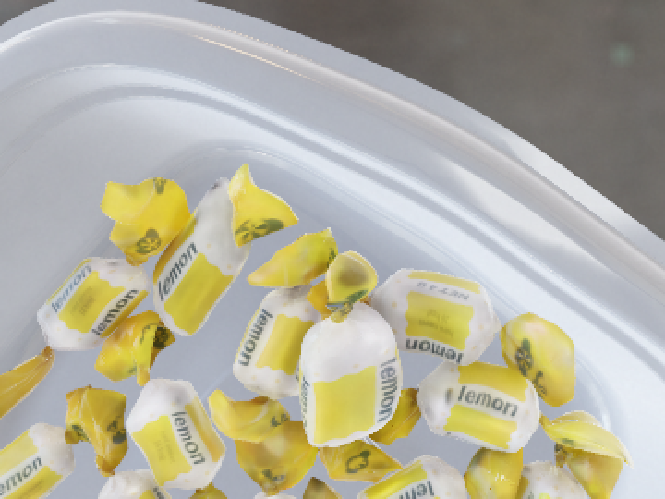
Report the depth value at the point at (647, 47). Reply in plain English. About 155 millimetres.
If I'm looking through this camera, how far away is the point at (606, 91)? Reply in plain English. Roughly 156 millimetres.
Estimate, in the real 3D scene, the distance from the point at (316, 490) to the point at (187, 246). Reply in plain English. roughly 62 millimetres
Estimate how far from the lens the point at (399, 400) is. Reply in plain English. 154 millimetres from the camera.
